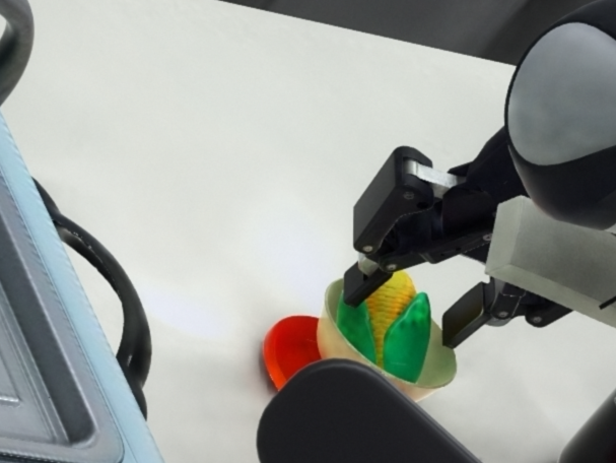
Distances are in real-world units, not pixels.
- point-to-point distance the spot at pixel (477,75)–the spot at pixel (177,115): 0.4 meters
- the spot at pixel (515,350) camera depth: 1.6 meters
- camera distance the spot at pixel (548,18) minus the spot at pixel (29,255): 1.3 meters
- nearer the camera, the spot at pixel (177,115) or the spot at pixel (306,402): the spot at pixel (306,402)
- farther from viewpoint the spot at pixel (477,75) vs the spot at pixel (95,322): the spot at pixel (477,75)
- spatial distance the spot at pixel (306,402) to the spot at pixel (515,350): 1.1 meters
